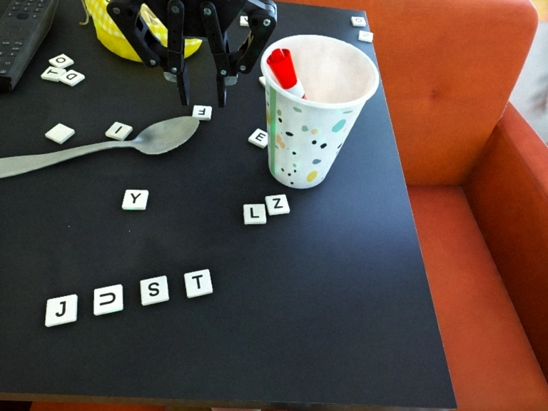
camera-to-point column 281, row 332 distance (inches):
10.1
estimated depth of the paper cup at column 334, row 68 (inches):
11.8
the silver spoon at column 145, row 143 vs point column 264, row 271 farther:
silver spoon at column 145, row 143
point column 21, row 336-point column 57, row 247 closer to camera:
point column 21, row 336
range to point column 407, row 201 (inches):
13.4
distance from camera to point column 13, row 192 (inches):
12.0
